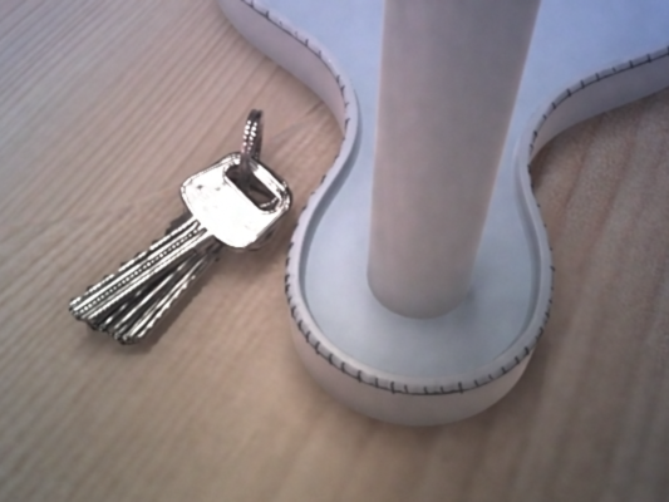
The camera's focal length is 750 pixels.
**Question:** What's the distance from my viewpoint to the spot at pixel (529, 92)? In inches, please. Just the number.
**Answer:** 7

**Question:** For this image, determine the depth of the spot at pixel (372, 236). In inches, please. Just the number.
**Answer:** 5

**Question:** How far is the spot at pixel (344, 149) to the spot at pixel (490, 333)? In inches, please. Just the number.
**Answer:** 2

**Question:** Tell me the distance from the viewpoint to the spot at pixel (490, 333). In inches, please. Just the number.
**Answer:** 6

